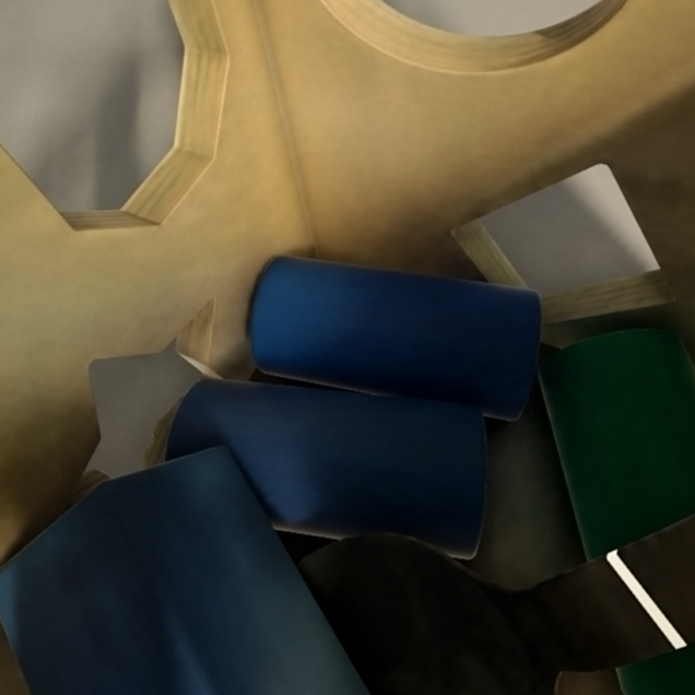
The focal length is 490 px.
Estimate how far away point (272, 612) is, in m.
0.074
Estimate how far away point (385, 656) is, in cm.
8.5
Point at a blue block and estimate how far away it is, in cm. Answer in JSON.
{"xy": [344, 350], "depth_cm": 10.5}
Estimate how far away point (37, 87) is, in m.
0.236
